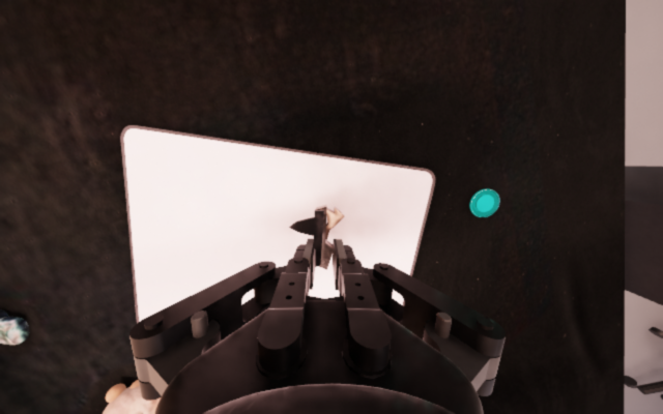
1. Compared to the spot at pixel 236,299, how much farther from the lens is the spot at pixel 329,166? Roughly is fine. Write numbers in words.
Eleven centimetres
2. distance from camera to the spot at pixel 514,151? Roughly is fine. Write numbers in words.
Twenty centimetres
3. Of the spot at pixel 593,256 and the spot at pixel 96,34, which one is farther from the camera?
The spot at pixel 593,256
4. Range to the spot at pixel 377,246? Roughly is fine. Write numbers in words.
Twenty-two centimetres
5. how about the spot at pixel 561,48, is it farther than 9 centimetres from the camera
Yes
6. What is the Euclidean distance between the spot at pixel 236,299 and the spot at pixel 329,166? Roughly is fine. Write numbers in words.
Fourteen centimetres
